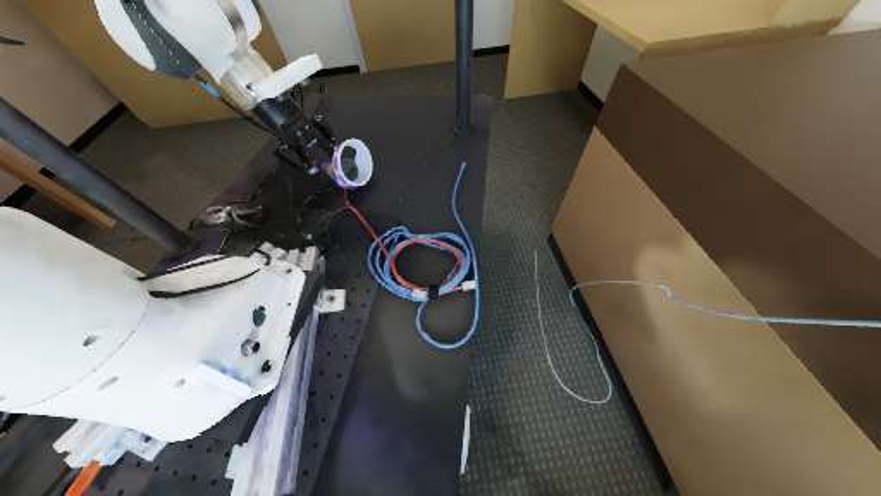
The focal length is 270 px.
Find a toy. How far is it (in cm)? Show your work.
Location: (345, 169)
Edges: (335, 181), (368, 148)
Apparent size = √((368 - 335)² + (181 - 148)²) = 47 px
True size ≈ 9.7 cm
Distance from the camera = focal length × true size / apparent size = 270 × 9.7 / 47 = 55.7 cm
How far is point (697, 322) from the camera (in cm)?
58.8
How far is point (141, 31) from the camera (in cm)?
30.7
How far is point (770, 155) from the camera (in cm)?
45.4
